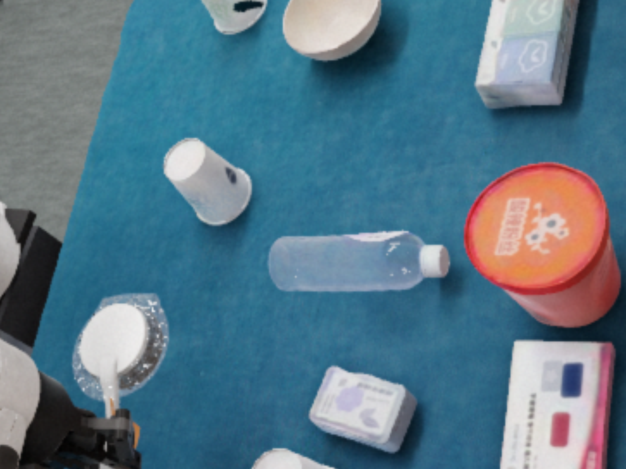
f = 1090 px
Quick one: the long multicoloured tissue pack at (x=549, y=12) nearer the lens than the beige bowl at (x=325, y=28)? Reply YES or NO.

YES.

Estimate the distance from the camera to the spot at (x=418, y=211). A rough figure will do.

Approx. 112 cm.

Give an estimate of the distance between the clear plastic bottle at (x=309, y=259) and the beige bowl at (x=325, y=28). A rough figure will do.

Approx. 33 cm.

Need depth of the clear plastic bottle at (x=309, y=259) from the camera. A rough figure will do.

Approx. 108 cm.

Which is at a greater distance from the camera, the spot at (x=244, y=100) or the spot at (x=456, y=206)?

The spot at (x=244, y=100).

